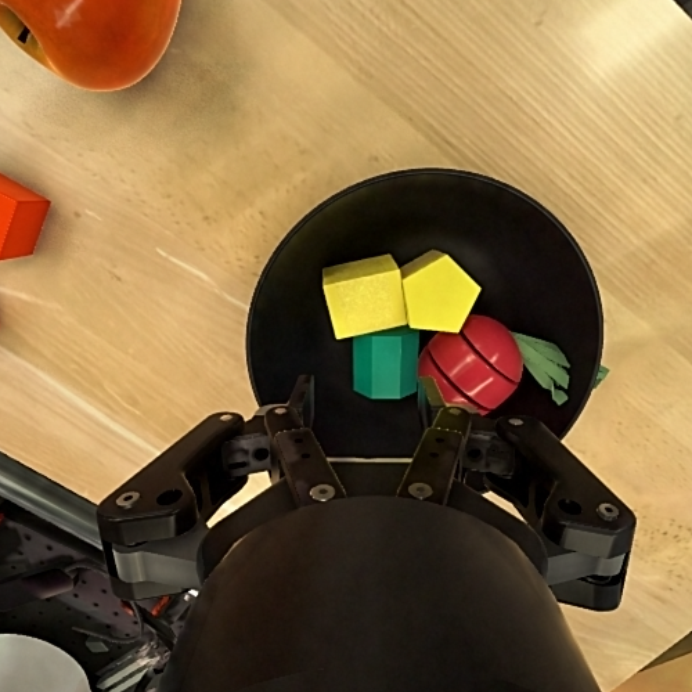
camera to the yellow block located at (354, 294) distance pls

Around 224 mm

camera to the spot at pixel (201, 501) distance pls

Around 142 mm

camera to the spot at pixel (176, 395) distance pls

Around 298 mm

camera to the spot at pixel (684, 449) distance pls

Around 296 mm

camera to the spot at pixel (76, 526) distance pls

Around 362 mm

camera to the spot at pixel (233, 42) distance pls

Around 231 mm

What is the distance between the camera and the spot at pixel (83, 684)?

Around 514 mm

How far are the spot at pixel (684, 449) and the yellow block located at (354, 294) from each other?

Around 256 mm

